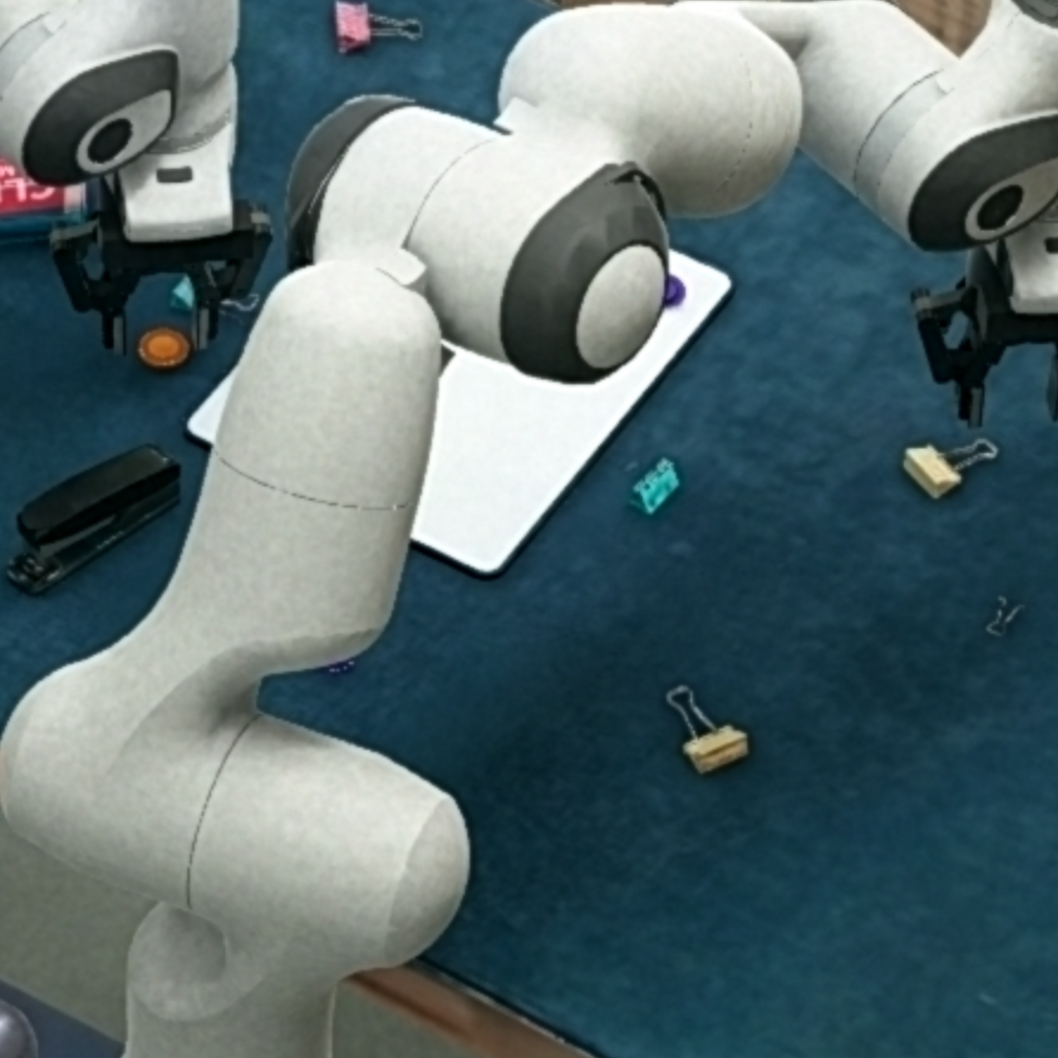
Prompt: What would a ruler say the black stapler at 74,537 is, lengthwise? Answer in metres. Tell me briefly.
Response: Estimated 0.12 meters.

